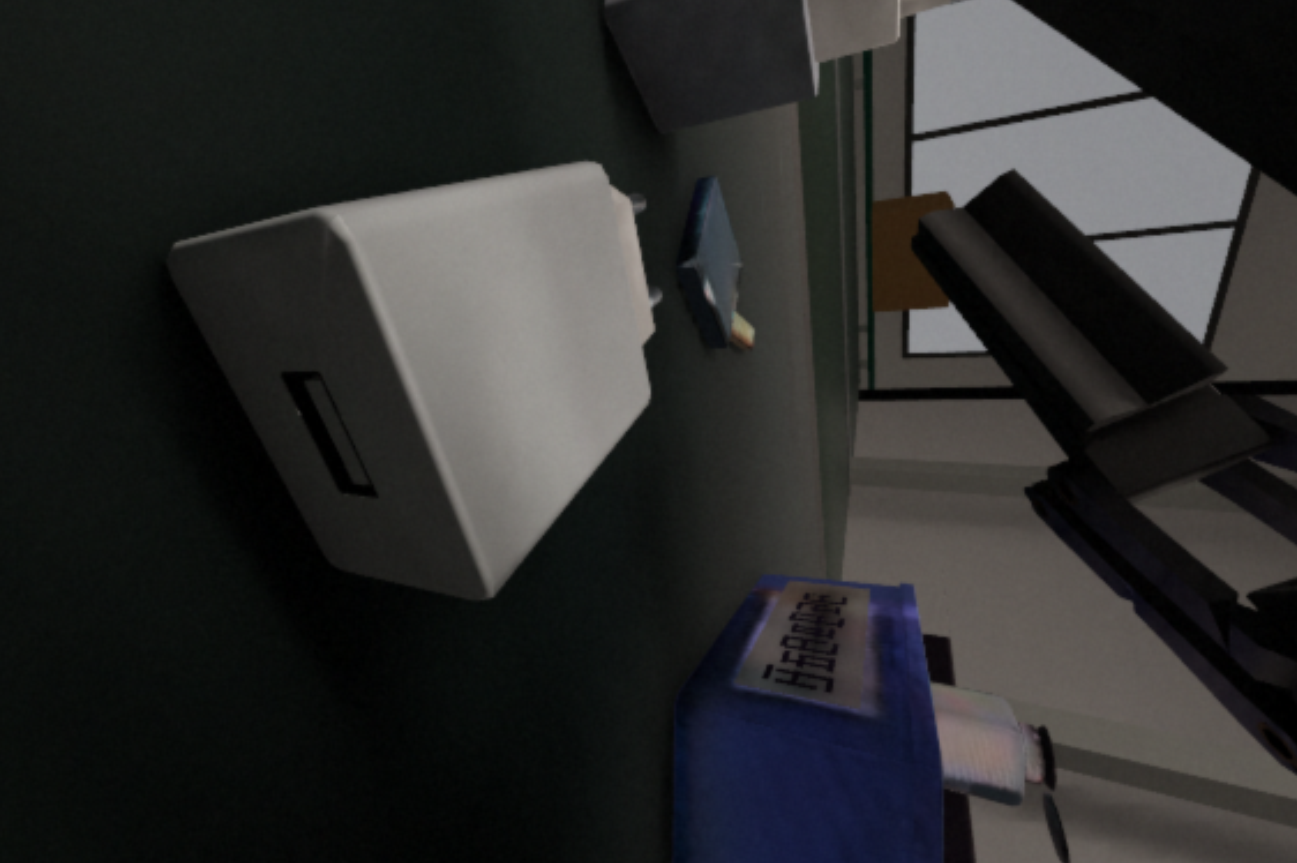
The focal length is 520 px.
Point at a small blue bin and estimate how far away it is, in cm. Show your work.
Pixel: (762, 755)
Endpoints: (674, 760), (941, 760)
Span in the image = 941 - 674 = 267 px
Real span ~ 7.2 cm
Depth = focal length * real span / span in the image = 520 * 7.2 / 267 = 14.0 cm
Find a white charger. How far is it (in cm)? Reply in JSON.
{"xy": [686, 19], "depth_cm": 11.5}
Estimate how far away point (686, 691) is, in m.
0.160
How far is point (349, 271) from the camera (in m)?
0.037
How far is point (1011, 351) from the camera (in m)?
0.108
